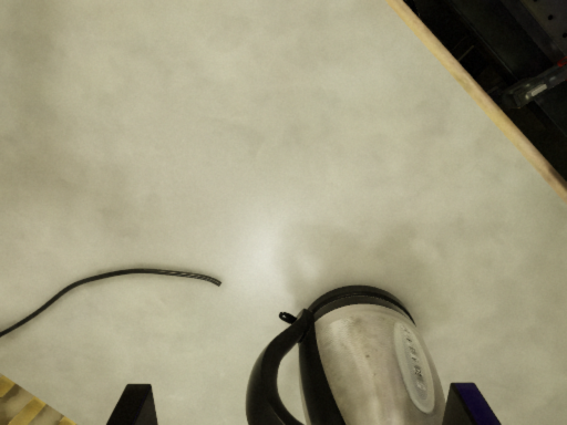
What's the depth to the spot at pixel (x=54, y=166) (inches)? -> 17.0
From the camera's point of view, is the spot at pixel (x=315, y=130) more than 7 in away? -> yes
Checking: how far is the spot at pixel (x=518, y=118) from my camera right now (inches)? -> 43.3
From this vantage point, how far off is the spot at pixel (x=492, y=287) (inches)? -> 17.9
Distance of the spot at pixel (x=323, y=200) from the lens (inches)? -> 16.9
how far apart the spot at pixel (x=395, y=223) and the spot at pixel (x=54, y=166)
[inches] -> 17.0
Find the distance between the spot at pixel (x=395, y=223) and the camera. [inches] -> 17.1
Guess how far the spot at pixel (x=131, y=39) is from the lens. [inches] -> 15.1
